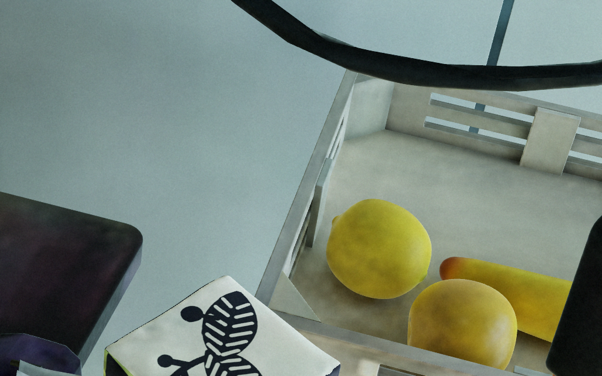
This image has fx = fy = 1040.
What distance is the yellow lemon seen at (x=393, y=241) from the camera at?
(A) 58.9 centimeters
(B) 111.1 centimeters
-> (A)
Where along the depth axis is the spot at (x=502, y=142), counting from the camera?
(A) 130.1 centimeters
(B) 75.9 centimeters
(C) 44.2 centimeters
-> (B)
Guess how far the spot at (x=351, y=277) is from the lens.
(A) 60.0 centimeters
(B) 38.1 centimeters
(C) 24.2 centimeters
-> (A)
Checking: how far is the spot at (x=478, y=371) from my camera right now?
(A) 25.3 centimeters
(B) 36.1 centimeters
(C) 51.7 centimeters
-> (C)
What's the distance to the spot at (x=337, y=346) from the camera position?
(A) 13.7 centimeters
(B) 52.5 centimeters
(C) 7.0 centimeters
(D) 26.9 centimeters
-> (B)
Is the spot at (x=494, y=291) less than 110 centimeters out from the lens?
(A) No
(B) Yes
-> (B)
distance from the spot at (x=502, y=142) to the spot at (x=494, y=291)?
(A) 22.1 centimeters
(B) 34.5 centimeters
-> (A)
